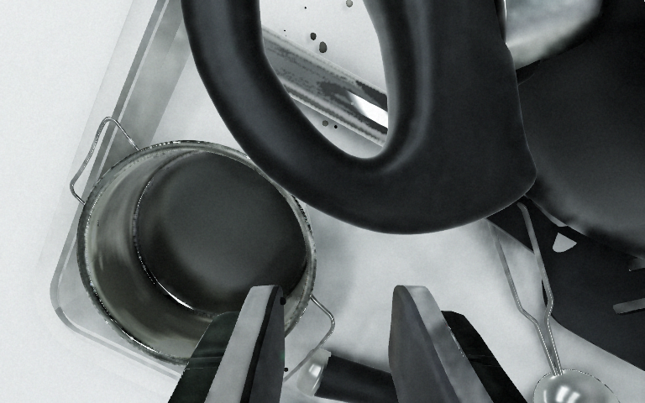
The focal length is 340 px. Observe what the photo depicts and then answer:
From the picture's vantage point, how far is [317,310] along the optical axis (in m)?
0.182

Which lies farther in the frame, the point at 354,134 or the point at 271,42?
the point at 354,134

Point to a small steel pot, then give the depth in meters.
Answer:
(182, 252), 0.176 meters

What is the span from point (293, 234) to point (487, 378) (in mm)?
127

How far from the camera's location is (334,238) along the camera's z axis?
17.4 cm

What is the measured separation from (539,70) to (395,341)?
0.074 meters

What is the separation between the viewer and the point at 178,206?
0.171 m

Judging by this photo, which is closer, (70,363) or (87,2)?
(87,2)

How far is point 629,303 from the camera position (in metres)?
0.178

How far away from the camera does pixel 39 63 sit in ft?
0.537

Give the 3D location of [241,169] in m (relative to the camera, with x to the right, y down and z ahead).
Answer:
(-0.039, -0.016, 0.167)

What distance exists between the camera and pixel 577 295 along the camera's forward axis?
170 mm

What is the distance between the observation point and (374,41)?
0.509 feet

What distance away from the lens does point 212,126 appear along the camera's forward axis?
16.4 centimetres

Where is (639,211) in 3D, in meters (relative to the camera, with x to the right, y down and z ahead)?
(0.079, 0.002, 0.086)

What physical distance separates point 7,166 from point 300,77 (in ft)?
0.517

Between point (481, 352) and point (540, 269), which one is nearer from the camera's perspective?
point (481, 352)

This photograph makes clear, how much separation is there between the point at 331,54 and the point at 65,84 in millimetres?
129
